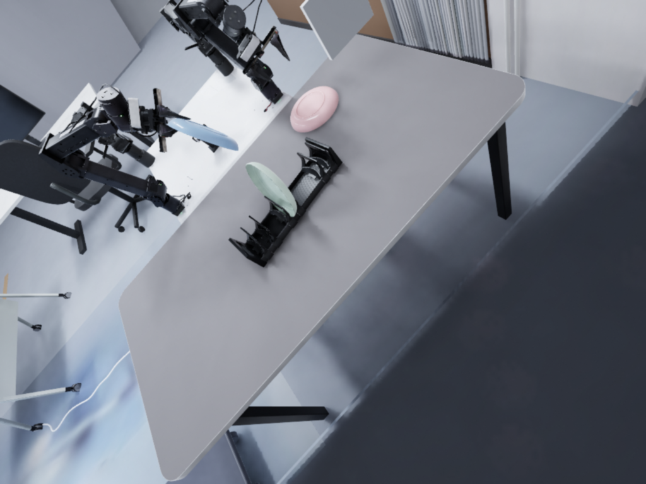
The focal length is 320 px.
- Looking at this photo, what's the depth of the blue plate near (200, 133) (centimeters)? Digits only.
= 83.7
- Looking at this photo, what's the depth of the spot at (124, 101) (centimeters)? Digits only.
= 86.4
- Looking at this photo, what's the depth of the pink plate near (302, 112) (centimeters)? Digits only.
= 113.7
- Looking at this photo, what's the depth of the black dish rack near (315, 170) (centimeters)? Digits only.
= 98.4
- Looking at this photo, what's the depth of the spot at (181, 17) (centimeters)? Digits only.
= 109.5
- Looking at this photo, what's the depth of the green plate near (276, 193) (centimeters)? Digits only.
= 98.3
- How much distance separates the camera from the spot at (503, 88) (centimeters)? Digits only.
= 80.3
- how far the pink plate near (302, 112) from the blue plate near (200, 133)
[centimeters] Digits only.
= 42.6
